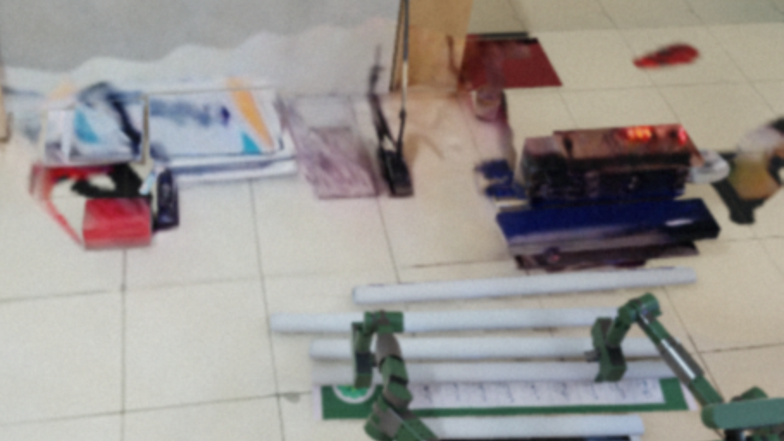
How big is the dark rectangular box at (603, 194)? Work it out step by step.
True size ~ 63.2 cm
Endpoints: (494, 204), (687, 188)
Size in the image = sqrt((687 - 494)**2 + (204 - 188)**2) = 194 px
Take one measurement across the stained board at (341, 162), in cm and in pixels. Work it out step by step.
True size ~ 24.0 cm
Endpoints: (314, 167), (382, 156)
Size in the image = sqrt((382 - 314)**2 + (167 - 156)**2) = 69 px
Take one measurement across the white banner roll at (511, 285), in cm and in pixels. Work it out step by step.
True size ~ 106.0 cm
Endpoints: (353, 295), (696, 275)
Size in the image = sqrt((696 - 353)**2 + (295 - 275)**2) = 344 px
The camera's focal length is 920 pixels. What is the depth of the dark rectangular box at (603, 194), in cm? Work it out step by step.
Depth = focal length * true size / size in the image = 920 * 63.2 / 194 = 299.7 cm
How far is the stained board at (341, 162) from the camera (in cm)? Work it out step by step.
Depth = focal length * true size / size in the image = 920 * 24.0 / 69 = 320.0 cm
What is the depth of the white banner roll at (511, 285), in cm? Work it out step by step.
Depth = focal length * true size / size in the image = 920 * 106.0 / 344 = 283.5 cm
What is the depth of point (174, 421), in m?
2.386
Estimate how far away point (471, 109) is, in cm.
344.2
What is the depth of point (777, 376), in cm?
261.8
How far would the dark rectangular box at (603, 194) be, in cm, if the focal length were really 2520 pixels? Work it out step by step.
Depth = focal length * true size / size in the image = 2520 * 63.2 / 194 = 820.9 cm
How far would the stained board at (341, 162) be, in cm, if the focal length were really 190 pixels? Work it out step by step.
Depth = focal length * true size / size in the image = 190 * 24.0 / 69 = 66.1 cm
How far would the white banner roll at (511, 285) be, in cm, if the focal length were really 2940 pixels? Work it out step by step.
Depth = focal length * true size / size in the image = 2940 * 106.0 / 344 = 905.9 cm
